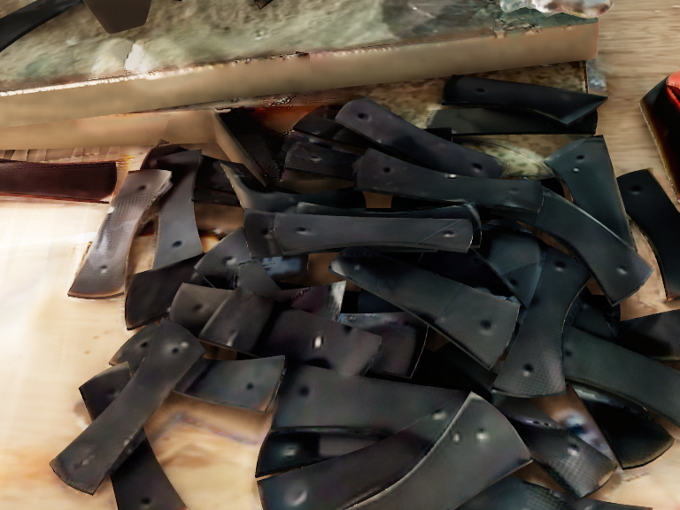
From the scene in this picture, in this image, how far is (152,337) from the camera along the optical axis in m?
0.433

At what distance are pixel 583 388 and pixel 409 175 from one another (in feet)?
0.322

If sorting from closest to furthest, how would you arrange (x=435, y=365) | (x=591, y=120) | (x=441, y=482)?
(x=441, y=482) → (x=435, y=365) → (x=591, y=120)

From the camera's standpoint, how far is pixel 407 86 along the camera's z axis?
49.6 centimetres

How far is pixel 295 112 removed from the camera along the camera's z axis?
491mm

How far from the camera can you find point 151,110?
49.9 cm

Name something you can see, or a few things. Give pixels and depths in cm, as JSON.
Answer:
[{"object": "dark punched strap", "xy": [88, 455], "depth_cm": 40.2}]

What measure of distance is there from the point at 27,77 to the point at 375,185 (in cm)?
14.2

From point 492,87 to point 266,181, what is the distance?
9.2 cm

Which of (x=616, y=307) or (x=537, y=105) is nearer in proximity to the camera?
(x=616, y=307)

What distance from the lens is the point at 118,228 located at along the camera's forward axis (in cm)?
47.1

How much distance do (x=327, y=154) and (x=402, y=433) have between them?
118 millimetres

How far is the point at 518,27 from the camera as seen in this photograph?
48.8 cm

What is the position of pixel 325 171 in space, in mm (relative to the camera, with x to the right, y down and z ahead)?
(-5, -29, 458)

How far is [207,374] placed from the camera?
41.4cm

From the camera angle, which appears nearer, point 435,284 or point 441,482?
point 441,482

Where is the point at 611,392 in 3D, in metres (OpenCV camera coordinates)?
(0.082, 0.042, 0.399)

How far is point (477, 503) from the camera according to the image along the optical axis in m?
0.379
